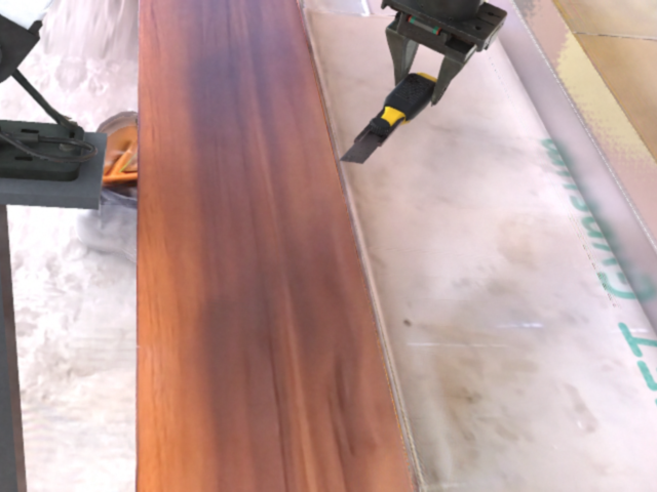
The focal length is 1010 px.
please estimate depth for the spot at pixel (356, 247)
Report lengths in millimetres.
824 mm.
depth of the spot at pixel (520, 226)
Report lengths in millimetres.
892 mm.
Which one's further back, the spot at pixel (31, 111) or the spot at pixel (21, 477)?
The spot at pixel (31, 111).
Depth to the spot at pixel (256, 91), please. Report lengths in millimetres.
972 mm.
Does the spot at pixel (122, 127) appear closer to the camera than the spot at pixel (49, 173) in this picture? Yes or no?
No.
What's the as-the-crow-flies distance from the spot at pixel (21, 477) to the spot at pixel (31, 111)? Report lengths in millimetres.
1507 mm.
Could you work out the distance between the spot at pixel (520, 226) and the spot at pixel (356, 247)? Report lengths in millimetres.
163 mm.
